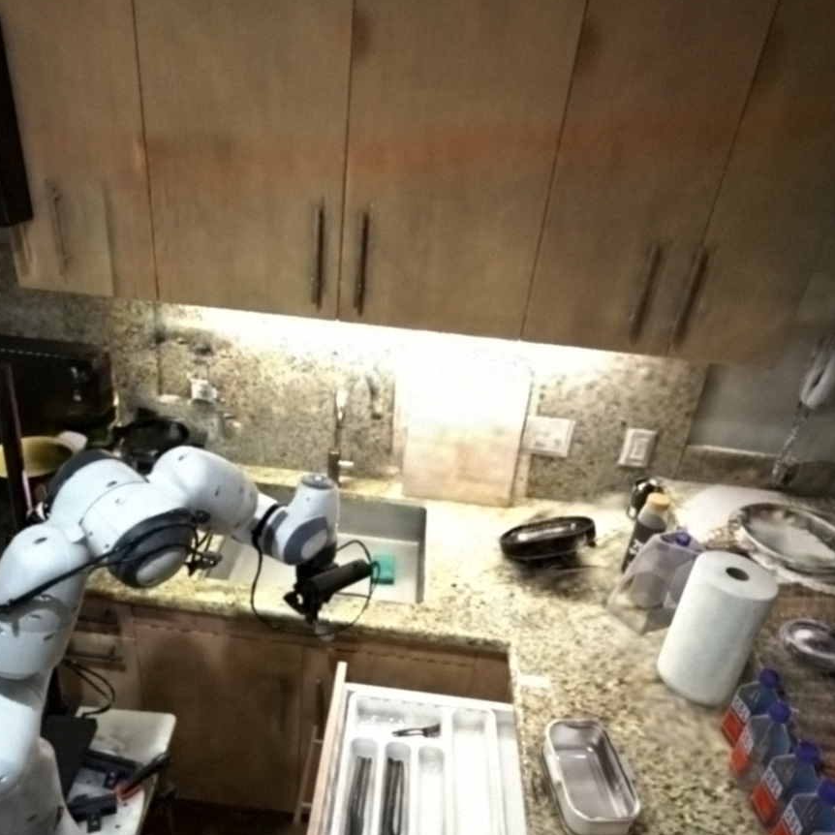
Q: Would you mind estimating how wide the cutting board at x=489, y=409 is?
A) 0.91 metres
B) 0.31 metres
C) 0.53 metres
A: B
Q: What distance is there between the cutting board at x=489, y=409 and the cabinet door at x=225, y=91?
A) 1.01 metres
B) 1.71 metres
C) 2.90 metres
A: A
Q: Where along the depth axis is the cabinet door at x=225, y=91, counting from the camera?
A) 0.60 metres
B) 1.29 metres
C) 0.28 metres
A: B
